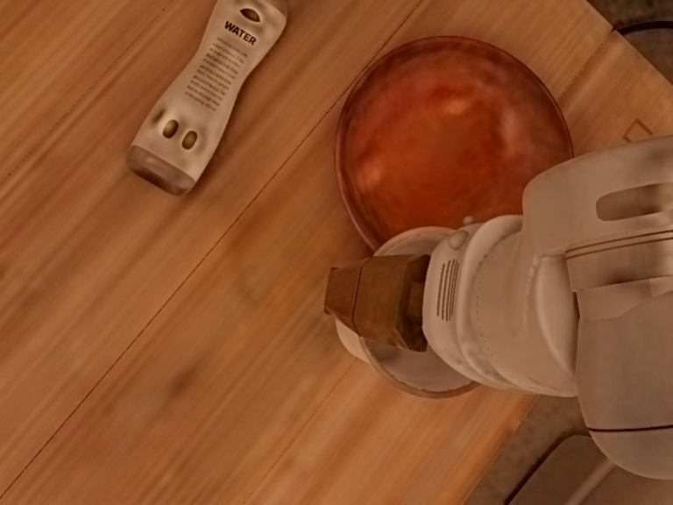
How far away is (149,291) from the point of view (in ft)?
2.61

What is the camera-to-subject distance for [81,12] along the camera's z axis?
2.639ft

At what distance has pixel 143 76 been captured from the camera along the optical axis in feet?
2.67

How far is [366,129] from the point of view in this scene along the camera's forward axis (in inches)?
33.07

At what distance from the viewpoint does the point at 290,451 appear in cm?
81.4

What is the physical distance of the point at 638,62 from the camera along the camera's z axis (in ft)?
3.07

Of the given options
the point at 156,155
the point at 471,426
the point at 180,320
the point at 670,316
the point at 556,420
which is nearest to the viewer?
the point at 670,316

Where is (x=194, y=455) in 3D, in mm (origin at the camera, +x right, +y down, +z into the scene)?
(-111, 158, 793)

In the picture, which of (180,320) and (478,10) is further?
(478,10)

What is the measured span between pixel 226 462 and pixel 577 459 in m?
0.60

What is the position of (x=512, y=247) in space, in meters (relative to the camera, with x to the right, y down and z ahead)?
(0.078, -0.002, 0.452)

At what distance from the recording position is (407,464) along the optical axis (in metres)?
0.84

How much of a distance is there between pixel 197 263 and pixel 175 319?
48 millimetres

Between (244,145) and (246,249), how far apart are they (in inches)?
3.36

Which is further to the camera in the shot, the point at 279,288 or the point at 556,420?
the point at 556,420

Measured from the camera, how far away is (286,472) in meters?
0.81

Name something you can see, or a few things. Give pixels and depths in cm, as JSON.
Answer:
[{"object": "white printed water bottle", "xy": [202, 122], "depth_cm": 76.3}]

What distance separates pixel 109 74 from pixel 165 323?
0.20 m
